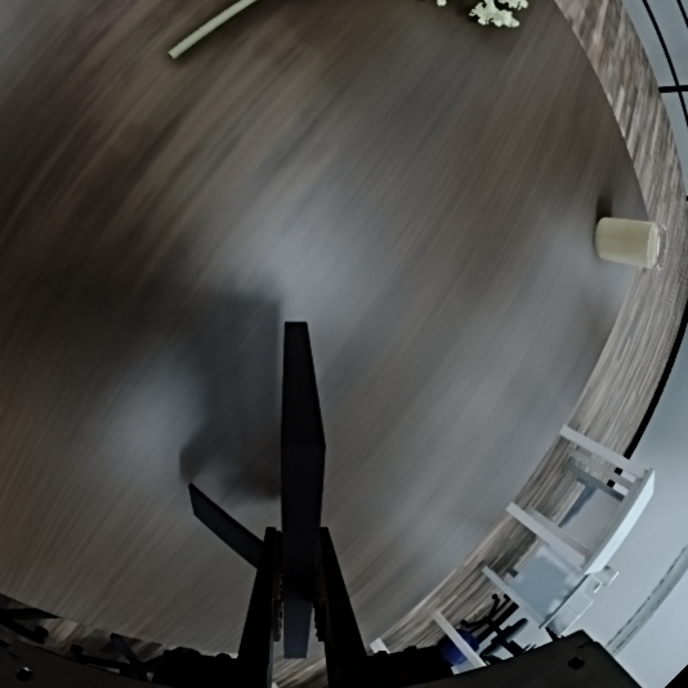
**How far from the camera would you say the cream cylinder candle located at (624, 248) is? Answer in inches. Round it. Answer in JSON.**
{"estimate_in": 13}

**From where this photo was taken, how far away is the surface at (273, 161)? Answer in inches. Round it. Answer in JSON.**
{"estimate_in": 7}

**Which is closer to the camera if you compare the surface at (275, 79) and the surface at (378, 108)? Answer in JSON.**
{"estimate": "surface at (275, 79)"}

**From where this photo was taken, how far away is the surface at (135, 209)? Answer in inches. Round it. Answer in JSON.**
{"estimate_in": 6}

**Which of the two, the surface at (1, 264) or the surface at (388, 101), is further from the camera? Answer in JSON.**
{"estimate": "surface at (388, 101)"}

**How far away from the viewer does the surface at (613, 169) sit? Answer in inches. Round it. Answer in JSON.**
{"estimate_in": 15}

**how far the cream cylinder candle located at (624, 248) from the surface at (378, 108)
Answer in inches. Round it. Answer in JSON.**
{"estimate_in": 13}

